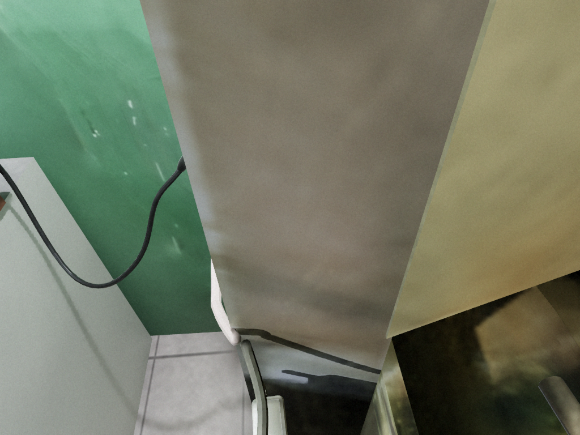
Query: Which is closer: point (269, 305), point (55, 174)?
Result: point (269, 305)
Query: distance from point (103, 392) to point (55, 174), in millimeters? Just the number.
Result: 602
Query: What's the 3D distance point (444, 233) to point (269, 305), in millimeters? Just the number.
Result: 134
Query: Please compute the straight-line distance between point (374, 285) and point (246, 212). [millimeters] Just the number.
Result: 117
Query: Quick one: depth of point (374, 285), in millimeters? Just the number.
Result: 270
Query: Could you figure out which of point (103, 392) and point (246, 212) is farther away?
Result: point (103, 392)
